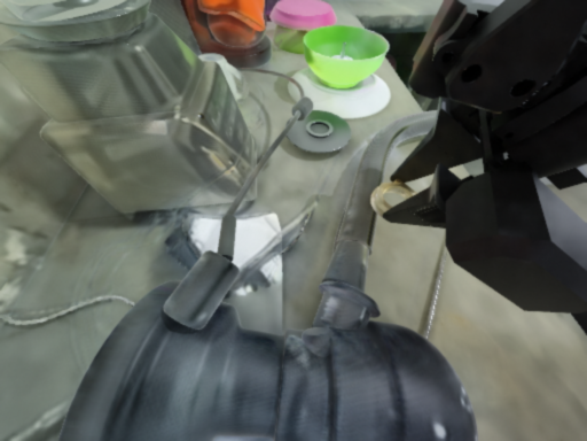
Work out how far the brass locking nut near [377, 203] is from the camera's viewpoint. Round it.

8 in

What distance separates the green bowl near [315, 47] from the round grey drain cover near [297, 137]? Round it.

10 in

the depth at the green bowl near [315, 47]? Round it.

16 in

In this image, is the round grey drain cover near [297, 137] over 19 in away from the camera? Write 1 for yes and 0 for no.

0

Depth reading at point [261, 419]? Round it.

4 in

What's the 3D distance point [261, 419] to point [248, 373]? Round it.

1 in

